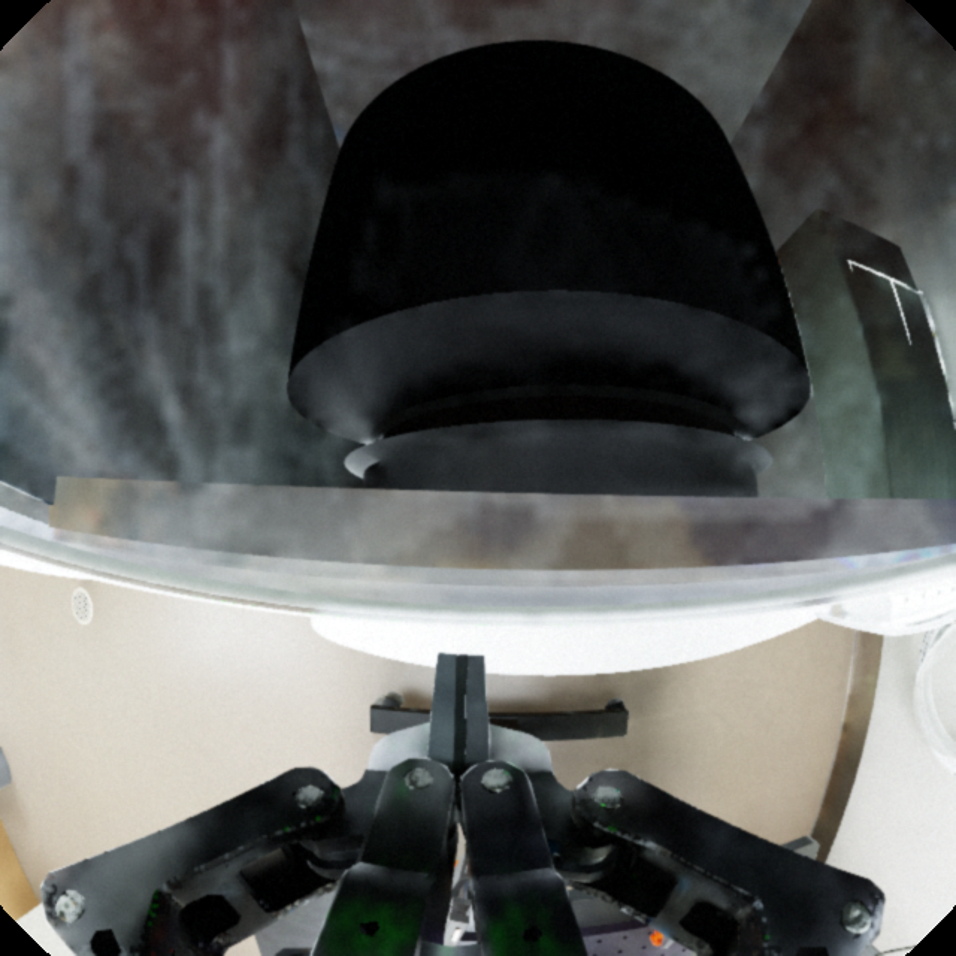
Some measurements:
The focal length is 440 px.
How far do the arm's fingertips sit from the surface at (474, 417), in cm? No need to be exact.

23 centimetres.

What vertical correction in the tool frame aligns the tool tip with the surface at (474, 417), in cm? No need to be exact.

The gripper should go 5 centimetres up.

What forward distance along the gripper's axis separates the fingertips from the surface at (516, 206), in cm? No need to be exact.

Estimated 19 centimetres.

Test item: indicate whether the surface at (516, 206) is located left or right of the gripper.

From what I can see, right.

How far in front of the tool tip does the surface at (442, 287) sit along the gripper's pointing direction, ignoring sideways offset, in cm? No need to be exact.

Approx. 18 centimetres.

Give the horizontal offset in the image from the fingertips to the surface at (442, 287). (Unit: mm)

Approximately 19 millimetres to the left.

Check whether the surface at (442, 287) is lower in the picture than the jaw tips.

No.

